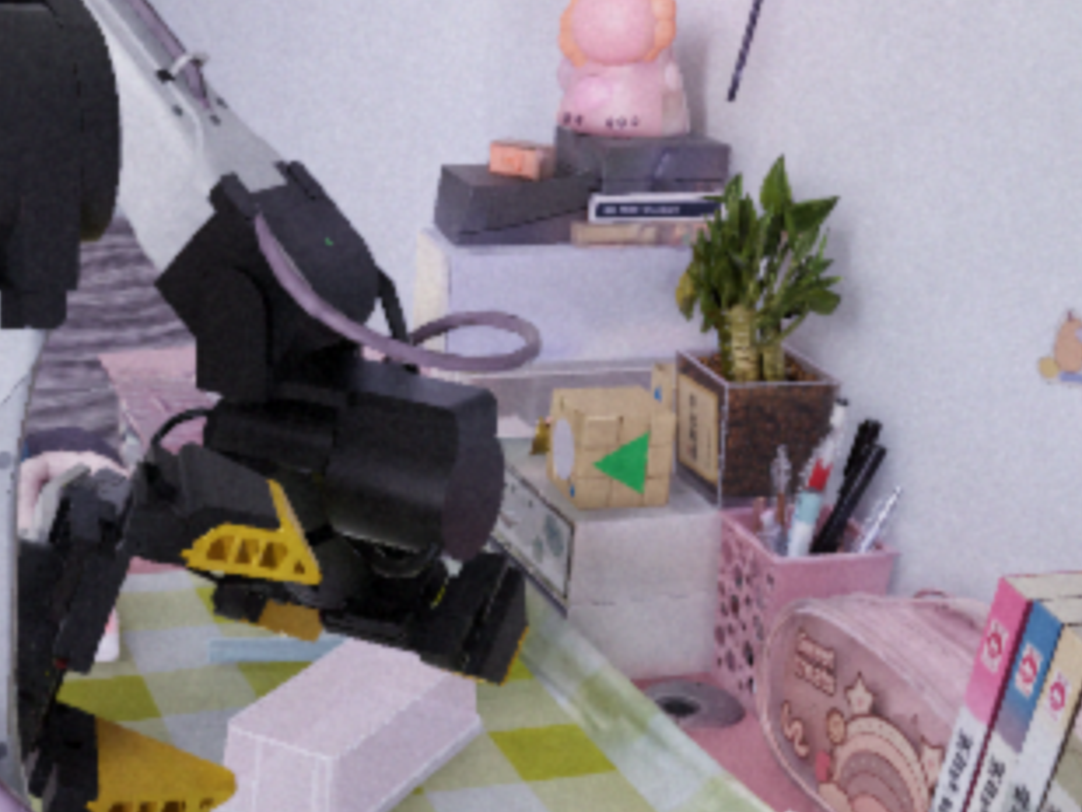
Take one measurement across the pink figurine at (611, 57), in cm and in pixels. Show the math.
Real size ~ 7.0 cm
Endpoints: (561, 57), (674, 57)
Size in pixels = 674 - 561 = 113 px
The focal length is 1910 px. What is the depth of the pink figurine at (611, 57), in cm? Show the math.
Depth = focal length * real size / size in pixels = 1910 * 7.0 / 113 = 118.3 cm
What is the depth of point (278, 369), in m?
0.821
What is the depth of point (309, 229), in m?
0.811
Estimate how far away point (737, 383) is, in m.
1.076
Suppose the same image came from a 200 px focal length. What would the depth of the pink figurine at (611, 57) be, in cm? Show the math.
Depth = focal length * real size / size in pixels = 200 * 7.0 / 113 = 12.4 cm
